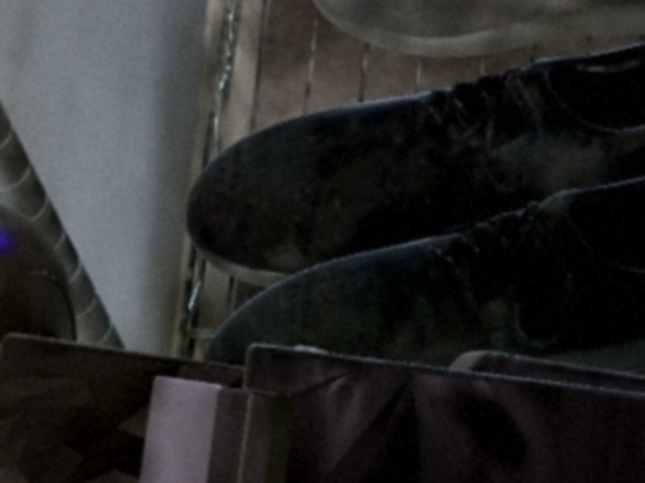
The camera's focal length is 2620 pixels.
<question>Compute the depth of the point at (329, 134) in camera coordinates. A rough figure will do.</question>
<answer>It's 133 centimeters away.</answer>
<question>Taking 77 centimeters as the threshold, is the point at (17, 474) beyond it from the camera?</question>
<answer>Nope.</answer>
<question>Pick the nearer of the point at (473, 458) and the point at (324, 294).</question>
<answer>It looks like the point at (473, 458) is nearer.</answer>
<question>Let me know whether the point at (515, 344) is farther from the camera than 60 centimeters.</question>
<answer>Yep.</answer>
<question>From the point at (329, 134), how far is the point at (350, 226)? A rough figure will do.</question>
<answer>Just about 5 centimeters.</answer>
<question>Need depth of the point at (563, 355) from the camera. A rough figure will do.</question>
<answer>It's roughly 127 centimeters from the lens.</answer>
